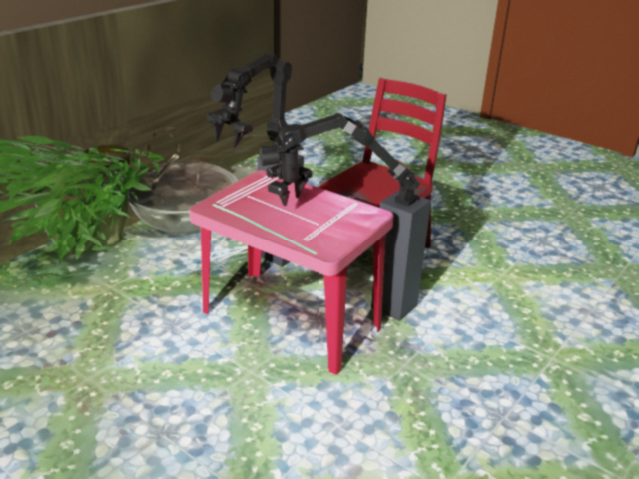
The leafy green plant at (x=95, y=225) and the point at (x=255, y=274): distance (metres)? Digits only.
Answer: 0.70
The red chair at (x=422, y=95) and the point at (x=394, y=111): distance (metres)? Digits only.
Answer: 0.16
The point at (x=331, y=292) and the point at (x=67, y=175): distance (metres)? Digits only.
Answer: 1.23
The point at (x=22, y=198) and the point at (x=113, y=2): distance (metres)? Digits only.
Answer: 1.18
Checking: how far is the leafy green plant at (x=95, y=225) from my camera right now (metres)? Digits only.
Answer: 2.89
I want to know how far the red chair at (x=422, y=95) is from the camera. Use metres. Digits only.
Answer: 3.05
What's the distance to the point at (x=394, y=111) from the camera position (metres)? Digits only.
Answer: 3.15
